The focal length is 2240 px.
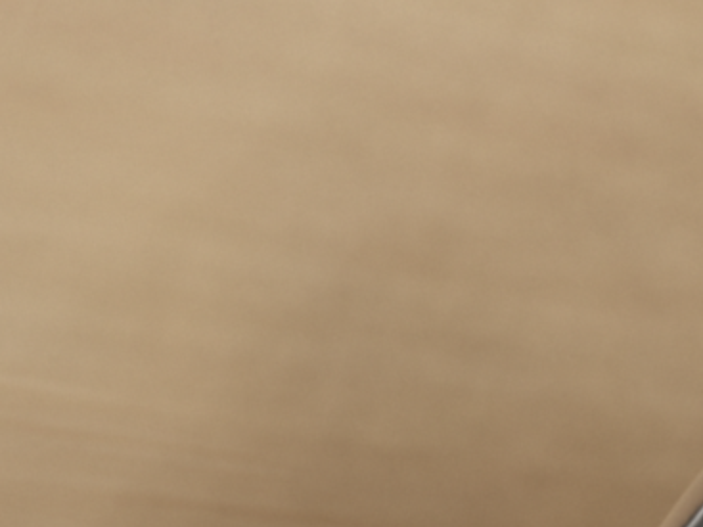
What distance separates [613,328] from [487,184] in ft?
0.065

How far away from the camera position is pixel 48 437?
192mm

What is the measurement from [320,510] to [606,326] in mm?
31

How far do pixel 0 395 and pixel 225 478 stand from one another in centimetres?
2.1

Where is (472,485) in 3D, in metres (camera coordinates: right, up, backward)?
(0.011, -0.020, -0.206)

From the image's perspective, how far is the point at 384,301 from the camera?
196 millimetres

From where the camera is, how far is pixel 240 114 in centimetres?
18.6

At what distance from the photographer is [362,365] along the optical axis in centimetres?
19.8

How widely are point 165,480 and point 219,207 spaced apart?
2.5 cm

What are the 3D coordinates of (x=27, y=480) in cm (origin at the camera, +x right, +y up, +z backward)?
(-2.7, -1.8, -19.3)

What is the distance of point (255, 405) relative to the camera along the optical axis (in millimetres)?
196

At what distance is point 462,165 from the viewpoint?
0.635ft

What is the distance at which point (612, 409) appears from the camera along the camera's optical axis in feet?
0.680

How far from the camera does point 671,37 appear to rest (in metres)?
0.195

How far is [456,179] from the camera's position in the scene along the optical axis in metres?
0.194

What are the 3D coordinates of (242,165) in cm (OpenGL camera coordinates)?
(-0.9, 0.8, -18.8)
